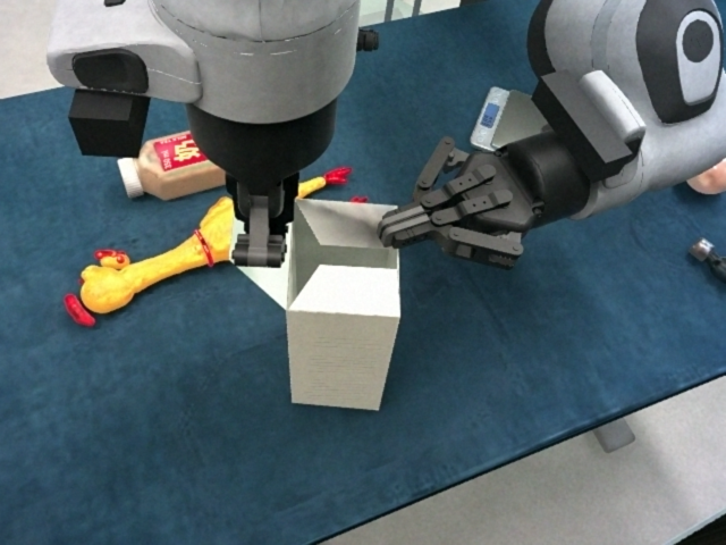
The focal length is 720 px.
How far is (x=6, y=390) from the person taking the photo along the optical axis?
69.3cm

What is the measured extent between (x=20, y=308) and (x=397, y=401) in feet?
1.29

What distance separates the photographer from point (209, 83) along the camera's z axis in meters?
0.30

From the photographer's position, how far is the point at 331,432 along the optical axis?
703 mm

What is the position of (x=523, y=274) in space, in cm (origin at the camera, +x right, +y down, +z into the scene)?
(18.0, 0.2, 81.3)

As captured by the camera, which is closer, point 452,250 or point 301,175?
point 452,250

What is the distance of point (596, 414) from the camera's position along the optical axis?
738 mm

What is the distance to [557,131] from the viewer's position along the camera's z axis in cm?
56.7

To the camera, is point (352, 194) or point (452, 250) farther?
point (352, 194)

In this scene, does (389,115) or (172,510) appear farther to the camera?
(389,115)

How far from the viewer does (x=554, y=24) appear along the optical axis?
25.77 inches

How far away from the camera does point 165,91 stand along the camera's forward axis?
0.31 metres

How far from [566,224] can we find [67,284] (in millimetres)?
560

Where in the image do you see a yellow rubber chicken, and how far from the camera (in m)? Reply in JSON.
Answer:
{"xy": [116, 286], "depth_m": 0.717}

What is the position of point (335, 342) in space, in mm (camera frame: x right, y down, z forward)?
(-22, 56, 586)

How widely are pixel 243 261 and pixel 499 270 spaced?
48.7 cm

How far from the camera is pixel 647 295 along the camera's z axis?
0.81 metres

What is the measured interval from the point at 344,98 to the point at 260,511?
0.51m
